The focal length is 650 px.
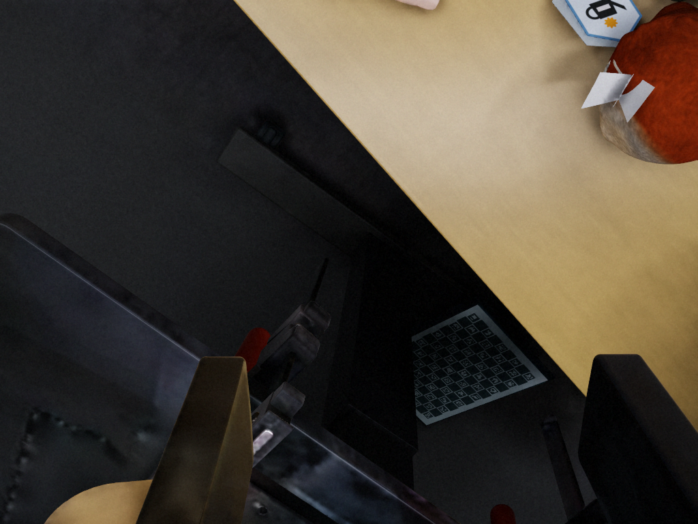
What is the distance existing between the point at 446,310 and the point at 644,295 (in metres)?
0.705

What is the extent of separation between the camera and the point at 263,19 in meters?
0.382

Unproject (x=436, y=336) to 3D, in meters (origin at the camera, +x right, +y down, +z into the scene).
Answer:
(0.156, 0.132, 1.165)

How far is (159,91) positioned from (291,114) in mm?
235

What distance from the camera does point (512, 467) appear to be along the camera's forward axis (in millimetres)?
1347

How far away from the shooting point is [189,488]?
76 mm

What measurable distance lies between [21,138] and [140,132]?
22.2 centimetres

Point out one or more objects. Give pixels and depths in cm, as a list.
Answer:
- checkered board (446, 355): 118.6 cm

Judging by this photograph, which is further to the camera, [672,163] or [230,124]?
[230,124]

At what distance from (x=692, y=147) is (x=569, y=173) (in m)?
0.081

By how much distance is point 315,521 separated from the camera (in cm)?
38.6

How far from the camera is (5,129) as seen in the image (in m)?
1.182

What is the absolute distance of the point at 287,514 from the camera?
38.3cm

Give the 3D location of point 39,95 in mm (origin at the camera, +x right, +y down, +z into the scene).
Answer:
(-547, -294, 1158)

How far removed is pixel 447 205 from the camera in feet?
1.349

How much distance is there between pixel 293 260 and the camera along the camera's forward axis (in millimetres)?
1229

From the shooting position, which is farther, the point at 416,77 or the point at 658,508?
the point at 416,77

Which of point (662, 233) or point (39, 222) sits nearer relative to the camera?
point (662, 233)
